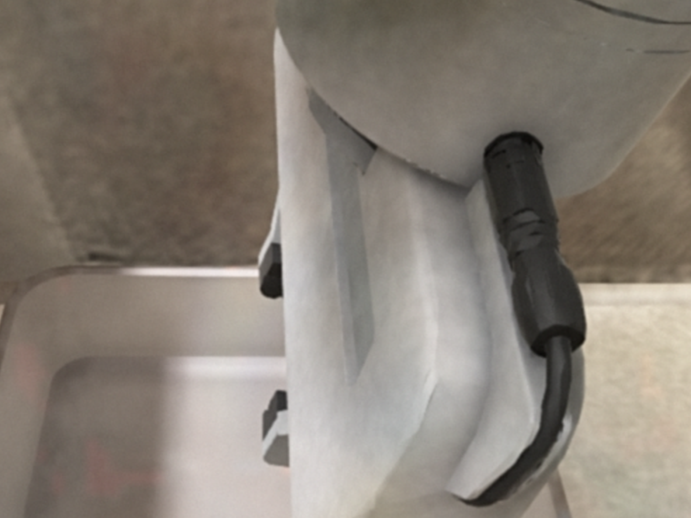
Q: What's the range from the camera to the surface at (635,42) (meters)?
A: Around 0.176 meters.
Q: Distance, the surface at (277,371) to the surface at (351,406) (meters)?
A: Around 0.320 meters.
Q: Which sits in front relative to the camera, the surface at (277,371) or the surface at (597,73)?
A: The surface at (597,73).
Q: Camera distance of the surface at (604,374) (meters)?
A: Around 0.534 meters.
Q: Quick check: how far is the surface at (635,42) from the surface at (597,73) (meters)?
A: Around 0.008 meters.
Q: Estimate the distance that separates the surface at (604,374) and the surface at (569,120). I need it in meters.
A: Around 0.370 meters.
